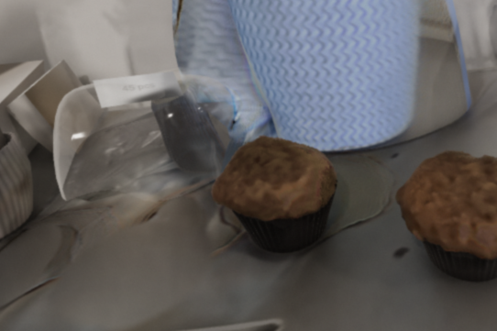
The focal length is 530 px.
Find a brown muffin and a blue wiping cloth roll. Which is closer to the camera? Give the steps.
Brown muffin: pixel (279, 204), depth ≈ 29.9 cm
Blue wiping cloth roll: pixel (330, 67), depth ≈ 40.4 cm
Depths: 29.9 < 40.4
Answer: brown muffin
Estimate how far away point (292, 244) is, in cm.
32.1
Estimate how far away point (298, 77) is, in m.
0.410
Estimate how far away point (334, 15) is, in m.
0.387
